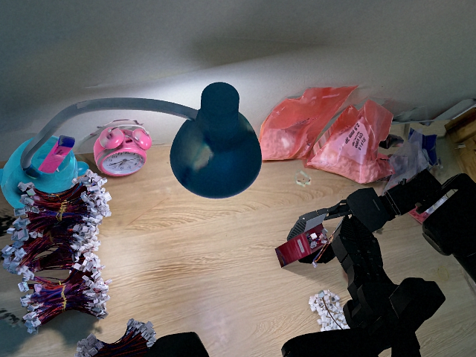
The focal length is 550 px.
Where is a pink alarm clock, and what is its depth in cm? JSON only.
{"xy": [124, 151], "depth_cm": 91.2}
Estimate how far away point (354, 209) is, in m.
1.003
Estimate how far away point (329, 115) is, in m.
1.115
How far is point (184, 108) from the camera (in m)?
0.651
